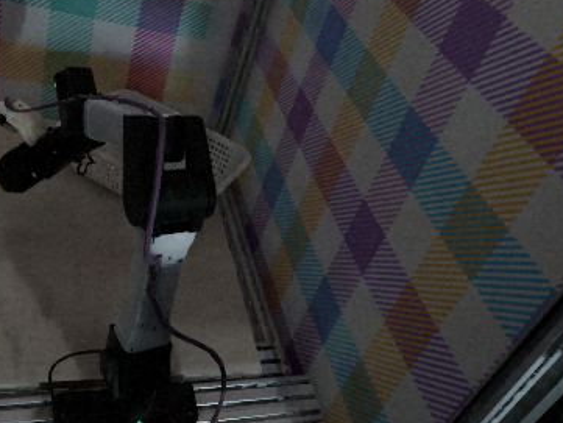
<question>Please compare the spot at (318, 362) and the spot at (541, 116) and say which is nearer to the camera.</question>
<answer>the spot at (541, 116)</answer>
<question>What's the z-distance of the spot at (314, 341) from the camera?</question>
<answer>approx. 104.9 cm</answer>
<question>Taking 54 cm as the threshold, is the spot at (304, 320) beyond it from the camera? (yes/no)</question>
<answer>yes</answer>
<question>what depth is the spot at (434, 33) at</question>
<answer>approx. 78.3 cm</answer>
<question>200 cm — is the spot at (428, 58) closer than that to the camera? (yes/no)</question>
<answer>yes</answer>
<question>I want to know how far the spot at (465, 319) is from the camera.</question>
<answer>approx. 69.7 cm</answer>
